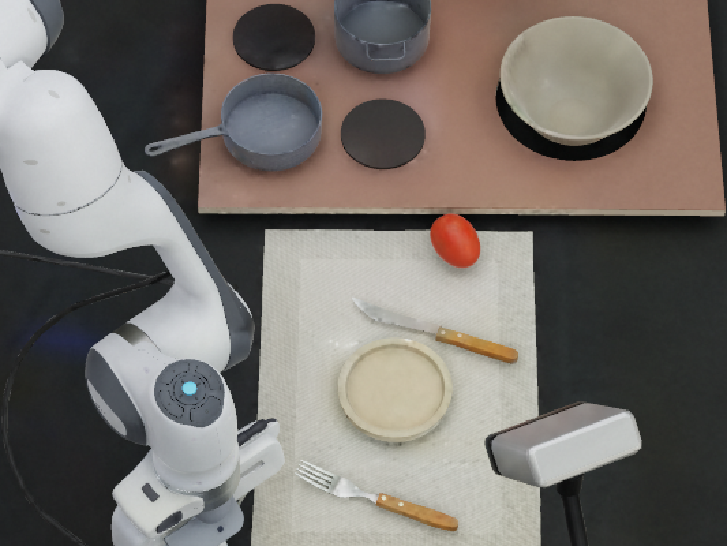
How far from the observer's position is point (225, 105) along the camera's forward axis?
117.33 inches

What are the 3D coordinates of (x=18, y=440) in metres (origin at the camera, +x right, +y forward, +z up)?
(-0.383, 2.827, -0.185)

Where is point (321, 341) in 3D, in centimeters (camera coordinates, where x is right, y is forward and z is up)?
(-4.8, 289.5, -7.8)

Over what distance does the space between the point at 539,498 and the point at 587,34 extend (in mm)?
596

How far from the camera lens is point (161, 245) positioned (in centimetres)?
249.2

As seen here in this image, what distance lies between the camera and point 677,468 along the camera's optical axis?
2811 millimetres

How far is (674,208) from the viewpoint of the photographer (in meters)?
2.947

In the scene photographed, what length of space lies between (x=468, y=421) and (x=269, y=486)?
0.235m

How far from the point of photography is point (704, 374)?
287.6cm

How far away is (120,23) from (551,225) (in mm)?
598

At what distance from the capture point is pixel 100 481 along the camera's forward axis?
2.800m

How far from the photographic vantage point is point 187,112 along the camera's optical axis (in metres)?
3.068

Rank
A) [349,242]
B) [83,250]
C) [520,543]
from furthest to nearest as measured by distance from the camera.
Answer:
[349,242], [520,543], [83,250]

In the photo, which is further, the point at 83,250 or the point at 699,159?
the point at 699,159

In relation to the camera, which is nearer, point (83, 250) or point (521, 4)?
point (83, 250)

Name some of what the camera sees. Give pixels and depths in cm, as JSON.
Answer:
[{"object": "beige bowl", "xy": [577, 83], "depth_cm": 307.7}, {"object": "red tomato", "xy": [461, 239], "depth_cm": 291.0}, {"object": "fork", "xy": [343, 486], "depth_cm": 279.1}, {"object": "knife", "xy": [487, 350], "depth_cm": 287.3}, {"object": "gray pan", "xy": [266, 113], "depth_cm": 300.8}, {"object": "beige round plate", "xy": [405, 392], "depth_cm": 284.8}]

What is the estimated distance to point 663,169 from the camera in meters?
2.976

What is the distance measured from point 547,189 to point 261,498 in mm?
505
